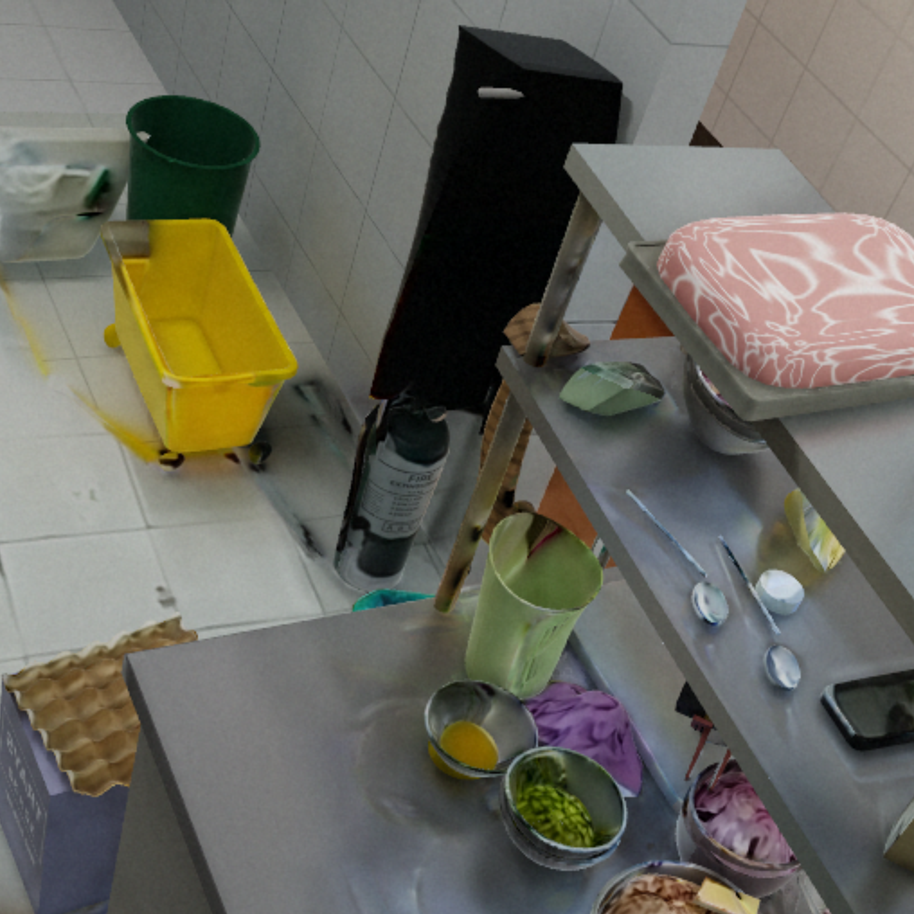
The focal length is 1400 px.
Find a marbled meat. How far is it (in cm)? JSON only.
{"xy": [860, 321], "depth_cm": 131.5}
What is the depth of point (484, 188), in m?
2.440
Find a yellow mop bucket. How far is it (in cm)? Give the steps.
Location: (200, 407)
Endpoints: (142, 219), (242, 446)
Apparent span = sqrt((242 - 142)**2 + (446 - 219)**2) = 248 px
Actual span ~ 56.9 cm
Depth = focal length * actual span / apparent span = 1400 * 56.9 / 248 = 321.2 cm
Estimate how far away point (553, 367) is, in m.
1.696
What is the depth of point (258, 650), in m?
1.838
